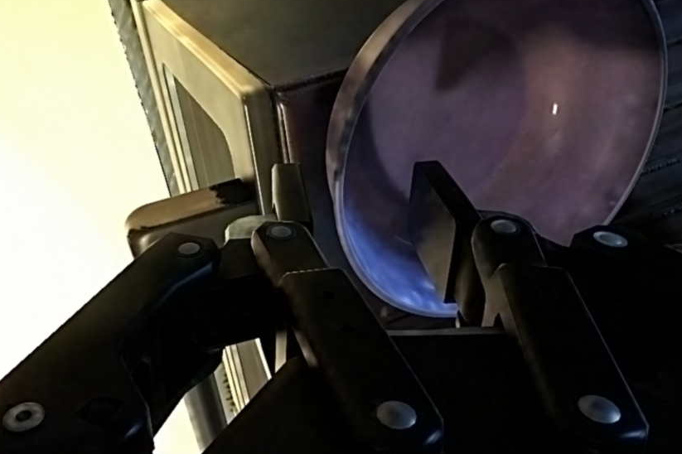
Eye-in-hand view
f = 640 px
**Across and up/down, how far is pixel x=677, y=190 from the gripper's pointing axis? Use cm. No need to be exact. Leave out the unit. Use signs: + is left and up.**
[-17, -5]

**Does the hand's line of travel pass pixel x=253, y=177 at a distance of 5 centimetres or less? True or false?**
true

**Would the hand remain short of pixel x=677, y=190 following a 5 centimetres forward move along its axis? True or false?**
true

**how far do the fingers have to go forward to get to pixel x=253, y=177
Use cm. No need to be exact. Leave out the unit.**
5

